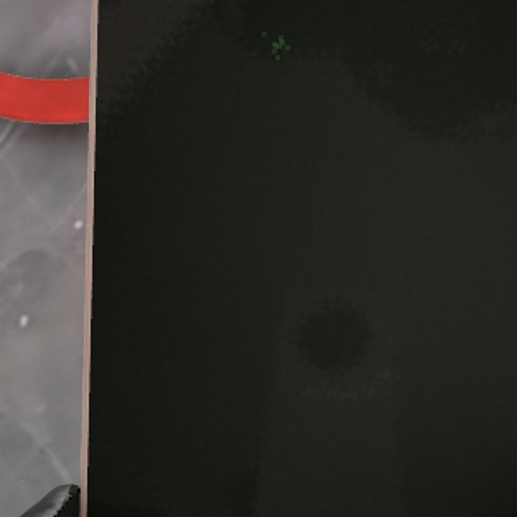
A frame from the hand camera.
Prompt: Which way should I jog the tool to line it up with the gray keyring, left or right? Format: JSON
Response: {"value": "left"}

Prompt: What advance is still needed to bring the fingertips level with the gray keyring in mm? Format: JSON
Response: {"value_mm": 156}

